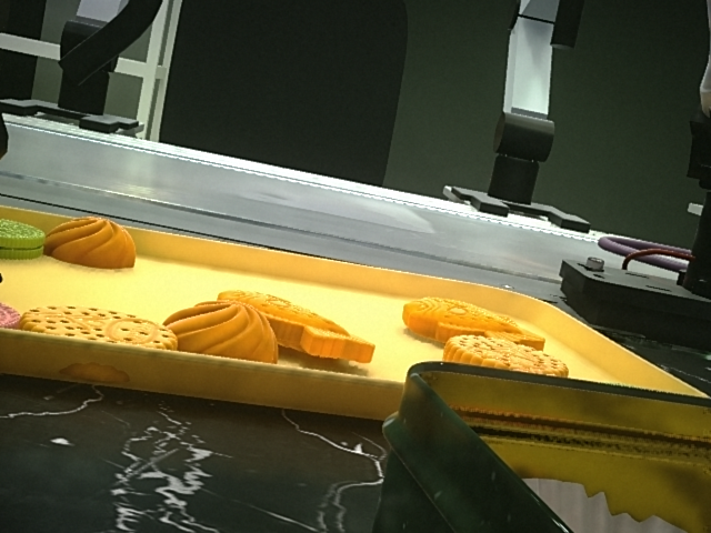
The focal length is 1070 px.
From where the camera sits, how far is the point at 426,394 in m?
0.18

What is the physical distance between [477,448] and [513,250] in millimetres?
723

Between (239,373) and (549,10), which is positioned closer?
(239,373)

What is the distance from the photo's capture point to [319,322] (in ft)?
1.29

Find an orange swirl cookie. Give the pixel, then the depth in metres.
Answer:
(74, 240), 0.477 metres

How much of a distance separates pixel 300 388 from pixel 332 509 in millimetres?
68

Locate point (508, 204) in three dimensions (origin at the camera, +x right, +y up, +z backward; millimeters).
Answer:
(178, 72, -1246)

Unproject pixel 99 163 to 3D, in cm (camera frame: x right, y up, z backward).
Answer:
(-20.8, 8.3, -86.8)

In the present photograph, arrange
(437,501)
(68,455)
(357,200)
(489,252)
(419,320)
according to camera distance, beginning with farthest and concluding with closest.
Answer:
(357,200), (489,252), (419,320), (68,455), (437,501)

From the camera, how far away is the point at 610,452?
21.5cm

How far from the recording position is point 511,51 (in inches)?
52.46

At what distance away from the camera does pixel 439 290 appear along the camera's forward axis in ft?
1.85

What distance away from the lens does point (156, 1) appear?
3.818 feet

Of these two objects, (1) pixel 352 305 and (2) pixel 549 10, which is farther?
(2) pixel 549 10

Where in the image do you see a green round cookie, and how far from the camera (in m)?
(11, 244), 0.455 m

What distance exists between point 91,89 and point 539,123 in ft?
1.72

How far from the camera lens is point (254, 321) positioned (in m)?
0.36

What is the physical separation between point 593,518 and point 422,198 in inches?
37.69

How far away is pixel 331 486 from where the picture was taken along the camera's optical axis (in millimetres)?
284
